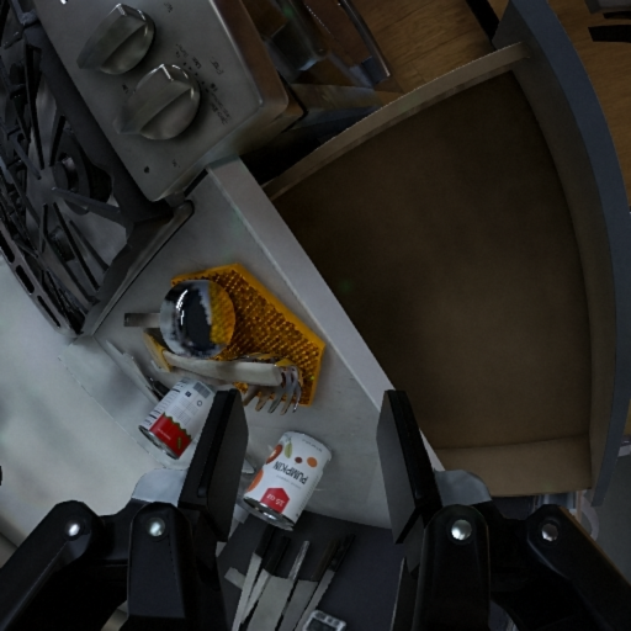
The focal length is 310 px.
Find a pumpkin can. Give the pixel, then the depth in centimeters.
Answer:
(298,477), 34.5 centimeters

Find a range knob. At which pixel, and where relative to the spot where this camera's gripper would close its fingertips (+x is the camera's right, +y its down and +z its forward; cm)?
(157, 100), offset (-9.1, -15.3, 4.7)

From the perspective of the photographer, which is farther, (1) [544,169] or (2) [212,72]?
(1) [544,169]

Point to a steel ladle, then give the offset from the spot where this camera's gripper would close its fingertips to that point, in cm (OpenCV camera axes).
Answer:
(195, 313), offset (-9.0, -3.0, 13.7)

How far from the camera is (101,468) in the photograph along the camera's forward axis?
1.844 ft

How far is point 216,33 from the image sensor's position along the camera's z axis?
135 mm

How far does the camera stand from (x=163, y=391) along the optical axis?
0.53 metres

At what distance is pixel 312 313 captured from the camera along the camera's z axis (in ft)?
0.81

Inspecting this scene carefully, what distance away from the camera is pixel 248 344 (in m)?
0.30

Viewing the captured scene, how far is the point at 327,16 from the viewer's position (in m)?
0.43

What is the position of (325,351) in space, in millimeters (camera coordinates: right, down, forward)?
(9, 31, 268)

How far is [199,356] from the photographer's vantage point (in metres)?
0.23

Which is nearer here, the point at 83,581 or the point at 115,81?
the point at 83,581

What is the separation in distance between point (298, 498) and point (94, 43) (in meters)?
0.47

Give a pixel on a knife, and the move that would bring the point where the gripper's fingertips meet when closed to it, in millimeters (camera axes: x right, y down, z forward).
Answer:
(243, 600), offset (-172, 658, 432)

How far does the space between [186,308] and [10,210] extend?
1.761 ft

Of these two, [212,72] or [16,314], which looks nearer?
[212,72]

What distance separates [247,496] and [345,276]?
12.69 inches

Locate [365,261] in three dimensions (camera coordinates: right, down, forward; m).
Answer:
(0.067, -0.072, 0.416)

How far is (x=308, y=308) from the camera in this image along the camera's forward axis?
246mm

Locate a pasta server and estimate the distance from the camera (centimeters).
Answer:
[293,386], 28.3 centimeters

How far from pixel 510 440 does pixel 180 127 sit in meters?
0.68
